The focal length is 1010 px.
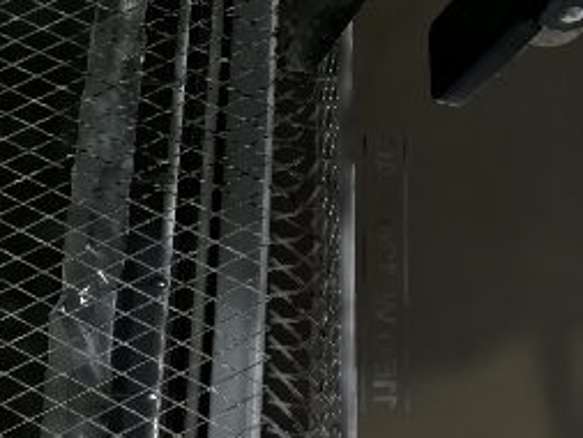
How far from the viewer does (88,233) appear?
0.238 meters

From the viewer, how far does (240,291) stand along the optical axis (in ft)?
1.093

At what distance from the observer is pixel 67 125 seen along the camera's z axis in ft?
0.923

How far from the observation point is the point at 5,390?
25.2 centimetres

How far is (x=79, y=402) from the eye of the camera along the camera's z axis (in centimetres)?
22.3

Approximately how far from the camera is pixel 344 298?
0.650 ft

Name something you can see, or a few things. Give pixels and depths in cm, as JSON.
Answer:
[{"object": "frying basket", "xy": [344, 160], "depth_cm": 21.0}]

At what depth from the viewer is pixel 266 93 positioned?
36.3cm

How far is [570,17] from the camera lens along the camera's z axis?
0.652 ft
